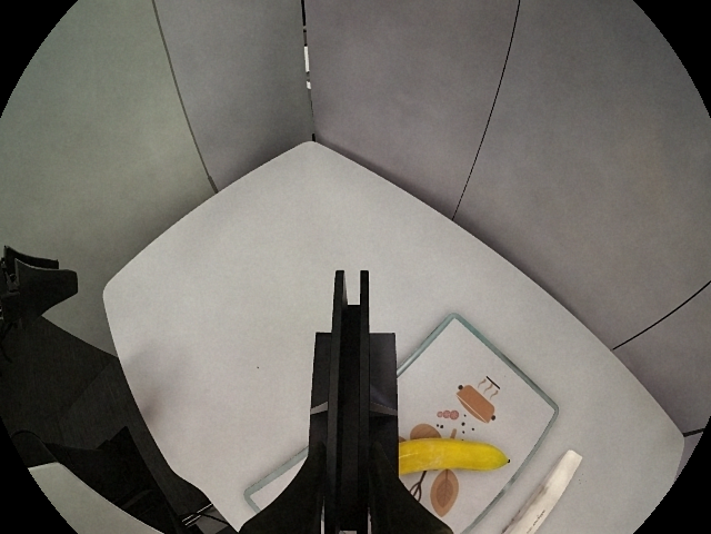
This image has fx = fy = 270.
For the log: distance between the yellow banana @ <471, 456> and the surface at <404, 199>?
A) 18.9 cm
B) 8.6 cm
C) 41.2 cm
C) 41.2 cm
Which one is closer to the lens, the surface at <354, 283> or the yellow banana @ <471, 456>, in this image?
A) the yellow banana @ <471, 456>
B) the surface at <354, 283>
A) the yellow banana @ <471, 456>
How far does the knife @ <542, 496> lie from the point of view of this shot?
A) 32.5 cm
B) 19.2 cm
B) 19.2 cm
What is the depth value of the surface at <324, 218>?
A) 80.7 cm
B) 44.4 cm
B) 44.4 cm
